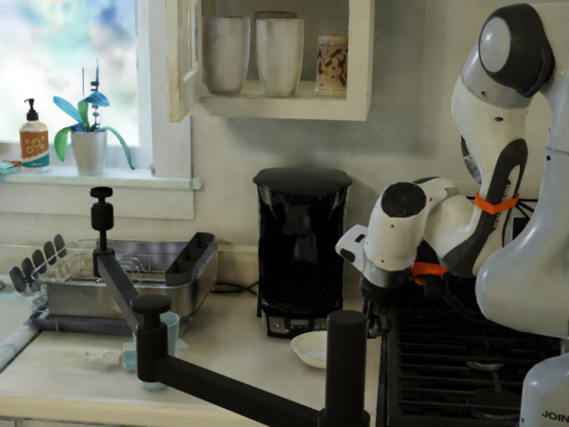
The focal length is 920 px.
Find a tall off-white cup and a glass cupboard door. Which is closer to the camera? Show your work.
Tall off-white cup: pixel (273, 41), depth: about 179.0 cm
Glass cupboard door: pixel (188, 93), depth: about 161.8 cm
Depths: 161.8 < 179.0
Closer: glass cupboard door
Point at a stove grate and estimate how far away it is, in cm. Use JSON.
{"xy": [395, 371], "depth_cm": 171.3}
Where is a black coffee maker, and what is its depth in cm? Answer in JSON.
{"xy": [287, 214], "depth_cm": 191.4}
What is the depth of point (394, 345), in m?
1.830
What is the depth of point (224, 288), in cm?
220.0
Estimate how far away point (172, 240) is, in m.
2.243
